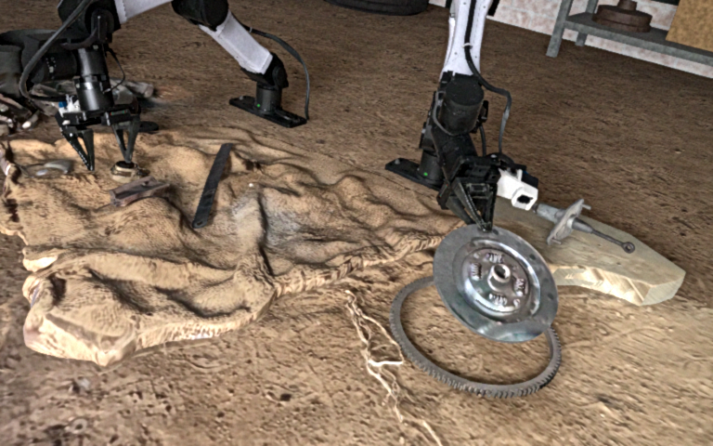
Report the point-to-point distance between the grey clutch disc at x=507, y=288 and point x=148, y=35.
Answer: Around 163.3 cm.
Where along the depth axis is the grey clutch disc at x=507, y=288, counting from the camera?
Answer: Roughly 83.7 cm.
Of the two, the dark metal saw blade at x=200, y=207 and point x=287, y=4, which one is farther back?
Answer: Point x=287, y=4 sits farther back.
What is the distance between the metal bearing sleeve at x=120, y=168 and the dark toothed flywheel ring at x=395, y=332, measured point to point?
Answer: ~58.5 cm
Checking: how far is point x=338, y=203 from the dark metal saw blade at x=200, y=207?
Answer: The distance is about 25.7 cm.
